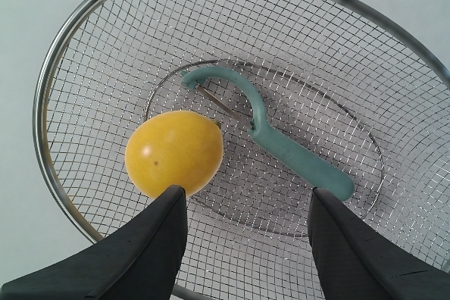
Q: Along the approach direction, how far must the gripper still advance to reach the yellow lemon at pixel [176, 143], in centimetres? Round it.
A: 6 cm
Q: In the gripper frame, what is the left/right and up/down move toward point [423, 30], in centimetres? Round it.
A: right: 15 cm, up: 5 cm
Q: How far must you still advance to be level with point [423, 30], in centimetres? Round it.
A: 19 cm
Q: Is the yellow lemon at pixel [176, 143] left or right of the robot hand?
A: left
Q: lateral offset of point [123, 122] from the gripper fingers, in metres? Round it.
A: left: 0.10 m
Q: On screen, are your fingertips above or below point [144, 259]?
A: above
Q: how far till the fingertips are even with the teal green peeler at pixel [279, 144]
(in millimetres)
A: 108 mm
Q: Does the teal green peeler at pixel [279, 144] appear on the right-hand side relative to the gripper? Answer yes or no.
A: yes
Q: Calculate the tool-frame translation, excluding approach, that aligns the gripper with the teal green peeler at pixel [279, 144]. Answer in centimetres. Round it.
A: right: 2 cm, down: 2 cm
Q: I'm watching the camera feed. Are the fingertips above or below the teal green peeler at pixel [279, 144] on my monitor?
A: below
